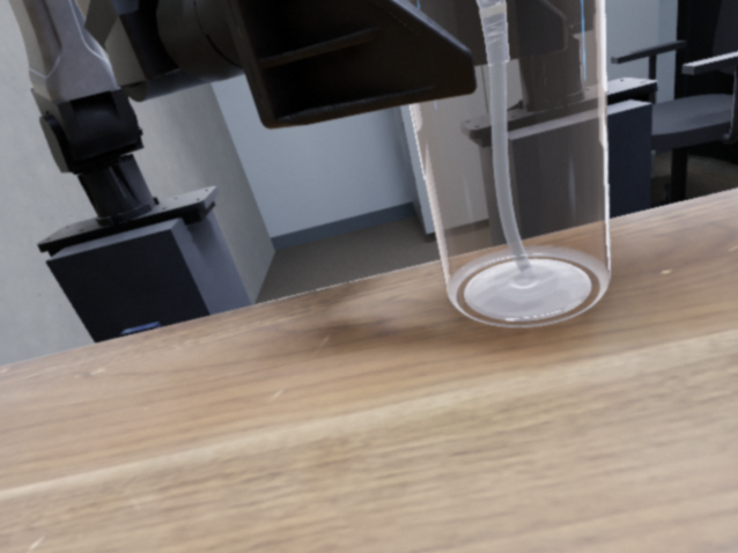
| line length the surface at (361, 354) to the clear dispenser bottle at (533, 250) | 8.2cm |
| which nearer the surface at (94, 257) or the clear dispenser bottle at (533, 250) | the clear dispenser bottle at (533, 250) |
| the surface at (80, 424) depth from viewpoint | 20.4cm |
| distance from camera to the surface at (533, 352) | 17.3cm |
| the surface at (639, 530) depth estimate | 10.9cm |
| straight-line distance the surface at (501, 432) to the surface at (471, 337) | 5.2cm |
